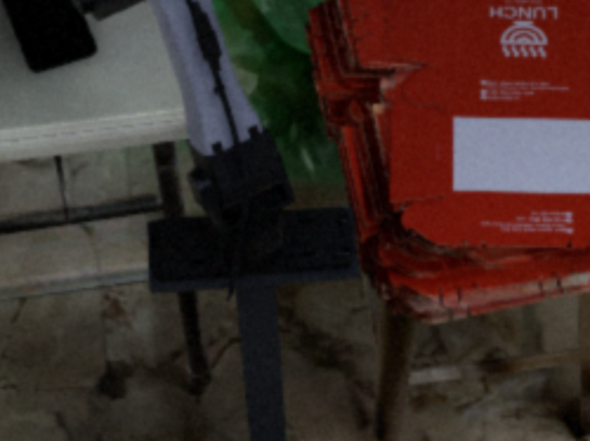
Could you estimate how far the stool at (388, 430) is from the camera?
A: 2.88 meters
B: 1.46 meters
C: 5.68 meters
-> A
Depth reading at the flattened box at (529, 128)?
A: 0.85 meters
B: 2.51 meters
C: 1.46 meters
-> B
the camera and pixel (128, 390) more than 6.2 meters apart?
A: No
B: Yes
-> A
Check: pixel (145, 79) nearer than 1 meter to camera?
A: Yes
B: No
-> B
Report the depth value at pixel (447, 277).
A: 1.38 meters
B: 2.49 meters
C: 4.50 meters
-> B
